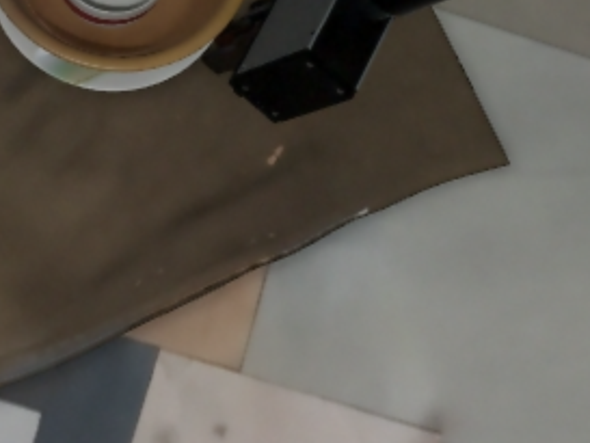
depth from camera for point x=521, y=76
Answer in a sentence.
I'd estimate 1242 millimetres.
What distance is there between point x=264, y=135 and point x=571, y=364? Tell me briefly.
272 millimetres
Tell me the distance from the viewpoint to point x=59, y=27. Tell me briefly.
Around 1163 millimetres.
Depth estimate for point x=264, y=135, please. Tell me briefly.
About 1195 millimetres from the camera.
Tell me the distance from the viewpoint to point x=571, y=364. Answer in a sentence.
I'd say 1206 millimetres.
